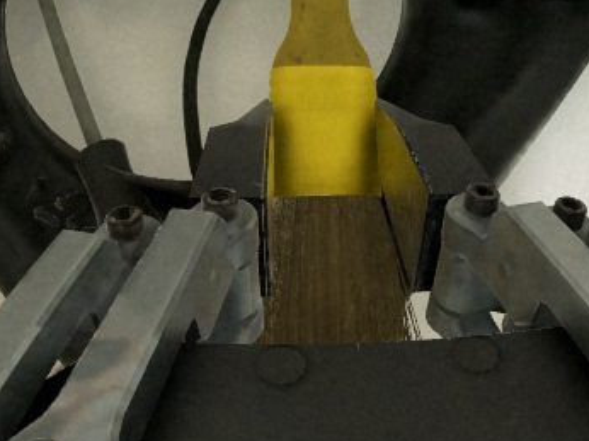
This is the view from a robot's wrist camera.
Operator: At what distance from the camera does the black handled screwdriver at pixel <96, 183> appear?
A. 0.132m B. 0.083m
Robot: A
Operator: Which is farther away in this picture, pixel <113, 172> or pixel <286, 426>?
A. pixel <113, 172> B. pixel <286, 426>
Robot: A
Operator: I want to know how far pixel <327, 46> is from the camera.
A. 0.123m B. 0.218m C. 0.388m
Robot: A
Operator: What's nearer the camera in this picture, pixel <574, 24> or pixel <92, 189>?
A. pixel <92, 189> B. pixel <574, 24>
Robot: A
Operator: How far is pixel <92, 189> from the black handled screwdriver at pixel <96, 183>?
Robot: 0.002m.
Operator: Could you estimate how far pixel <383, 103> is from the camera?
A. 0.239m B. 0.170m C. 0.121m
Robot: C
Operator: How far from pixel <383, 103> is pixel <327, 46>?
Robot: 0.020m.
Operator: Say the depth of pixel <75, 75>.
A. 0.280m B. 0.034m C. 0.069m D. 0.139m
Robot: D
